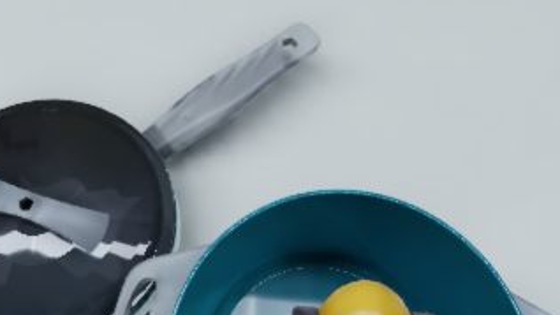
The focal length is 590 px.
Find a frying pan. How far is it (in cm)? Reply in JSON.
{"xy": [180, 127], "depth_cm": 27.1}
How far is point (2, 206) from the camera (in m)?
0.235
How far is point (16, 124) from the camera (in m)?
0.260
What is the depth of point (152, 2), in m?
0.322
